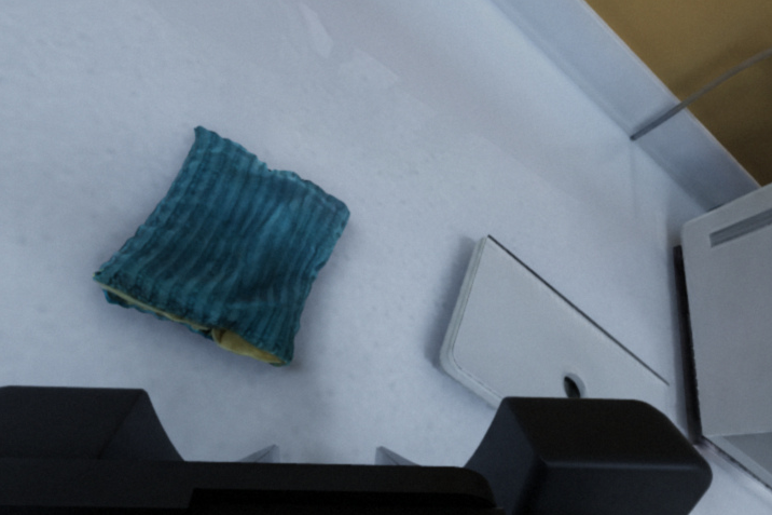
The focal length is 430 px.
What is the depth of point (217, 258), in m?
0.183
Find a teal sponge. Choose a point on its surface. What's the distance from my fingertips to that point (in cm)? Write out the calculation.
Where the fingertips would meet: pixel (327, 457), depth: about 15.9 cm
Teal sponge: pixel (196, 248), depth: about 17.8 cm
Ahead = object depth - fingertip depth = 17.8 - 15.9 = 1.9 cm
Right of the fingertips: about -5.5 cm
Down from the fingertips: about -7.9 cm
Distance = sqrt(ahead^2 + right^2 + down^2) = sqrt(1.9^2 + (-5.5)^2 + (-7.9)^2) = 9.8 cm
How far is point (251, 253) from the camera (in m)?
0.188
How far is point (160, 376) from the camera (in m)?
0.174
